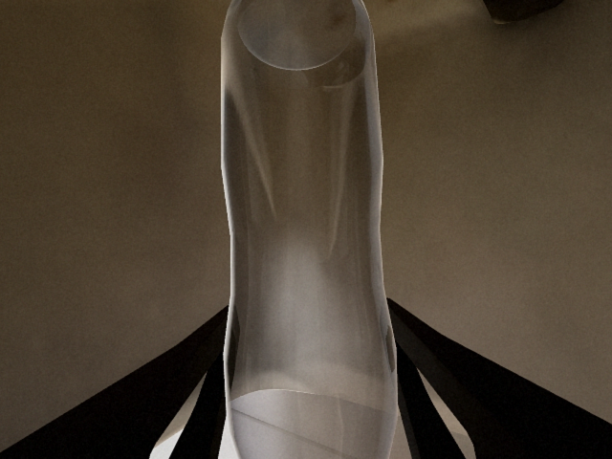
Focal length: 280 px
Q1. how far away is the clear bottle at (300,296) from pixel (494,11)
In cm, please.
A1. 19.9

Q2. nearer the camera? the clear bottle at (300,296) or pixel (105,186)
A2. clear bottle at (300,296)

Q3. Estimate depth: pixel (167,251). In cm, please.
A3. 15.0

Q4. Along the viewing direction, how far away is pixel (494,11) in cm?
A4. 16.3

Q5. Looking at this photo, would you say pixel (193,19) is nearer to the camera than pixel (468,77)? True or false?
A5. True

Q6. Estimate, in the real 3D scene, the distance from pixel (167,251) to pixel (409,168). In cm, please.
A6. 16.8

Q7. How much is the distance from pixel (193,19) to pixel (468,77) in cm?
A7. 17.3

